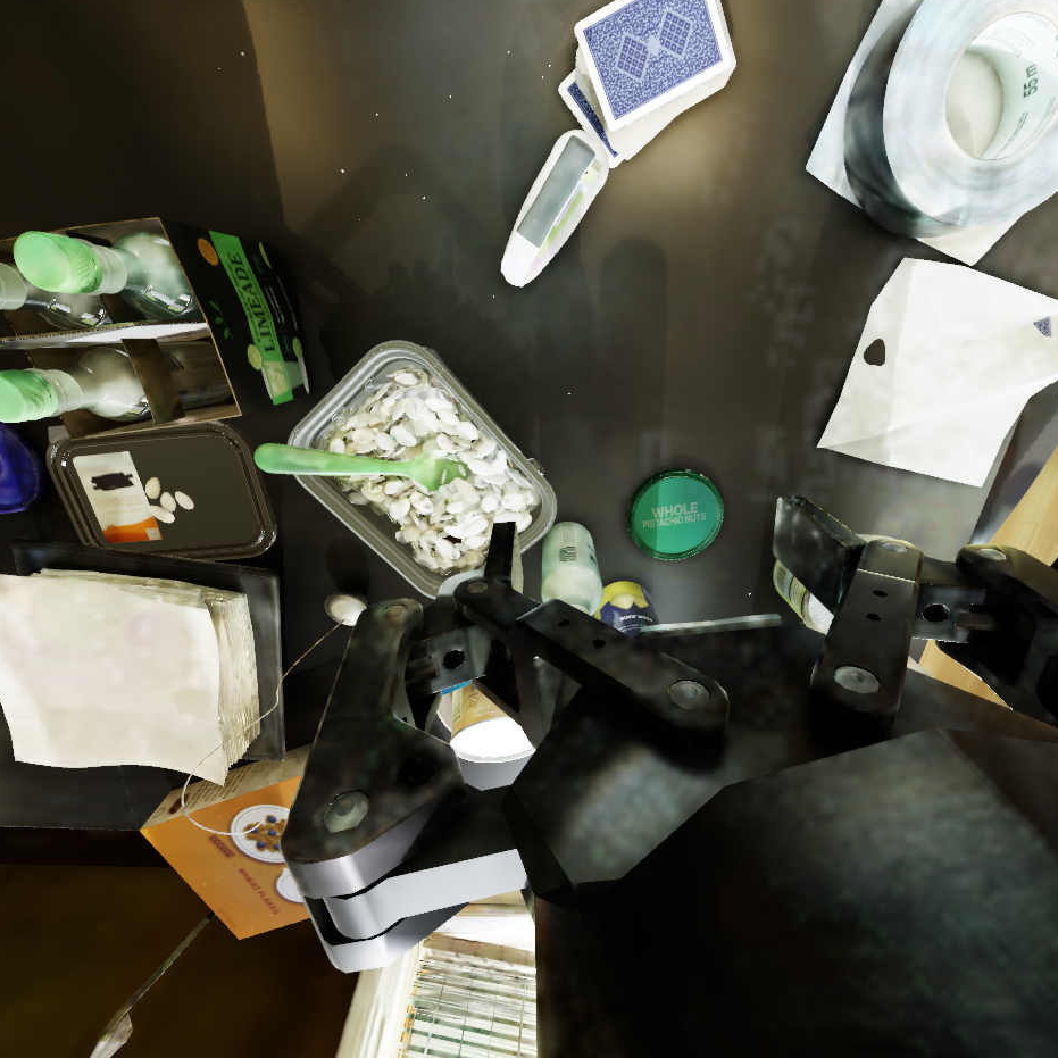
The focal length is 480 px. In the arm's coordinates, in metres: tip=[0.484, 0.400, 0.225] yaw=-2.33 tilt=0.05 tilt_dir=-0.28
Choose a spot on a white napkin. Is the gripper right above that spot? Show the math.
White napkin: at (964, 365)
Going straight down, the gripper lands at: (585, 409)
Error right in the picture ≈ 0.319 m
Error up in the picture ≈ 0.010 m
Picture right, in the arm's axes = (cos(yaw), sin(yaw)) = (cos(-2.33), sin(-2.33)) = (-0.688, -0.725)
Picture up, in the arm's axes = (-sin(yaw), cos(yaw)) = (0.725, -0.688)
Move = error right * picture right + error up * picture up = 0.319 * (-0.688, -0.725) + 0.010 * (0.725, -0.688) = (-0.212, -0.238) m
Goal = tip + move = (0.484, 0.400) + (-0.212, -0.238) = (0.272, 0.162) m
Distance to move = sqrt((-0.212)^2 + (-0.238)^2) = 0.319 m
Lined up (within 0.02 m)? 0.319 >= 0.02, so no
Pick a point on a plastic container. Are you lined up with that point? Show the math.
Plastic container: at (338, 400)
Going straight down, the gripper lands at: (585, 409)
Error right in the picture ≈ -0.184 m
Error up in the picture ≈ 0.032 m
Picture right, in the arm's axes = (cos(yaw), sin(yaw)) = (cos(-2.33), sin(-2.33)) = (-0.688, -0.725)
Picture up, in the arm's axes = (-sin(yaw), cos(yaw)) = (0.725, -0.688)
Move = error right * picture right + error up * picture up = -0.184 * (-0.688, -0.725) + 0.032 * (0.725, -0.688) = (0.150, 0.111) m
Goal = tip + move = (0.484, 0.400) + (0.150, 0.111) = (0.634, 0.511) m
Distance to move = sqrt(0.150^2 + 0.111^2) = 0.187 m
Lined up (within 0.02 m)? 0.187 >= 0.02, so no
